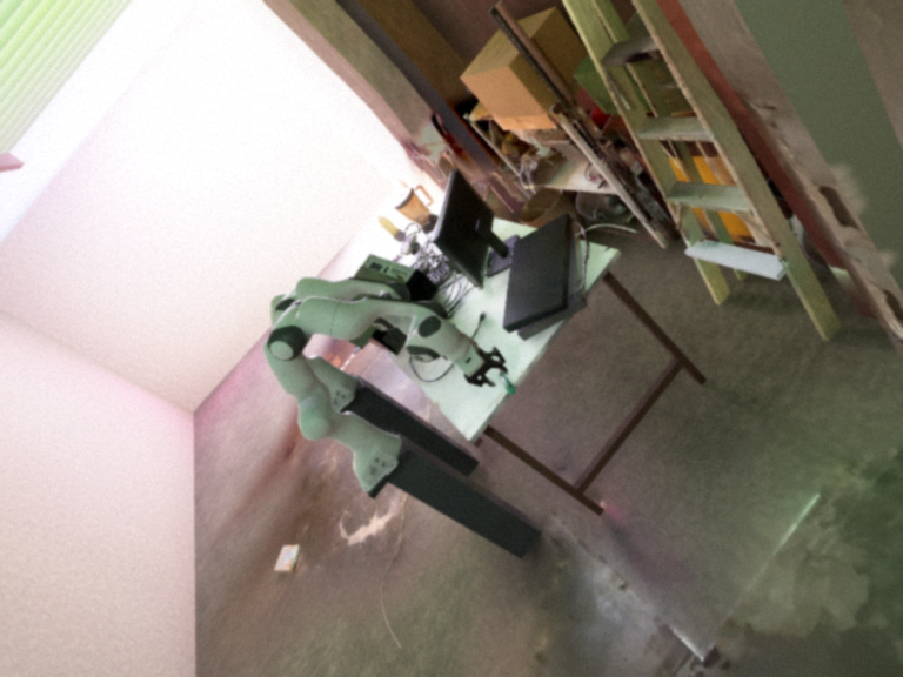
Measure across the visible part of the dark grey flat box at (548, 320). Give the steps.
Actual span ~ 25.4 cm
Opposite edges: (522, 339), (586, 294)
Apparent span = sqrt((586 - 522)**2 + (339 - 294)**2) = 78 px
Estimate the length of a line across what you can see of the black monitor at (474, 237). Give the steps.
Actual span ~ 35.5 cm
Opposite edges: (443, 203), (504, 270)
Apparent span = sqrt((504 - 443)**2 + (270 - 203)**2) = 91 px
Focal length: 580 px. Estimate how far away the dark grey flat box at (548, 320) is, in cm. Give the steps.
Distance from the camera = focal length * actual span / apparent span = 580 * 25.4 / 78 = 188.9 cm
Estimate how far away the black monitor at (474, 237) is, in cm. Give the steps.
Distance from the camera = focal length * actual span / apparent span = 580 * 35.5 / 91 = 226.3 cm
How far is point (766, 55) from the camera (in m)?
1.157
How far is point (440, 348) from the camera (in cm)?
158.8
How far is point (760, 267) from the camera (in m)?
1.982
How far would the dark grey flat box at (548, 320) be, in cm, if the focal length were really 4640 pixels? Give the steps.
Distance from the camera = focal length * actual span / apparent span = 4640 * 25.4 / 78 = 1511.0 cm
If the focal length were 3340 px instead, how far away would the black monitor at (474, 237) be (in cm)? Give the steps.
Distance from the camera = focal length * actual span / apparent span = 3340 * 35.5 / 91 = 1303.0 cm
